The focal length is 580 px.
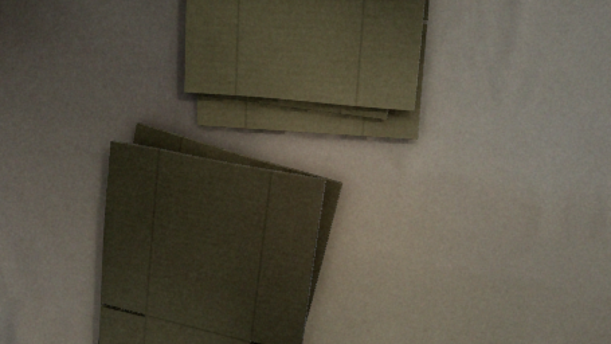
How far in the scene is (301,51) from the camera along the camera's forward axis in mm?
507

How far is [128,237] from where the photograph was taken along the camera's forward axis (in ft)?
1.864

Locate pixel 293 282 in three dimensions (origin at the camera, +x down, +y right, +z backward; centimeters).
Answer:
(10.2, -1.1, -52.9)

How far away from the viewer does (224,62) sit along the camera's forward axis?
52.8cm

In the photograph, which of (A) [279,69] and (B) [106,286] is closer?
(A) [279,69]

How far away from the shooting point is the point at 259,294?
540 mm

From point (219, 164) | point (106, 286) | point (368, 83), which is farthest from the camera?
point (106, 286)

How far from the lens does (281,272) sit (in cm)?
53.1

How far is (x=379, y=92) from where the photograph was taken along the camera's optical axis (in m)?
0.495

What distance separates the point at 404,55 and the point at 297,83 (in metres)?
0.097

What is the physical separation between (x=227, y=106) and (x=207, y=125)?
0.028 meters

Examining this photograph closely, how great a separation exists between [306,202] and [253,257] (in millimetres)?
76

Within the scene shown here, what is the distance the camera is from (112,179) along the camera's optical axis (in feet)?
1.849

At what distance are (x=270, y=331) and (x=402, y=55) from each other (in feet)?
0.915

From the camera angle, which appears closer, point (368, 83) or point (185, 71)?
point (368, 83)

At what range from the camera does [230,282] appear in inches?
21.52

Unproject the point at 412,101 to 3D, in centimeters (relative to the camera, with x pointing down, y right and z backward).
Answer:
(-6.0, 9.1, -48.8)
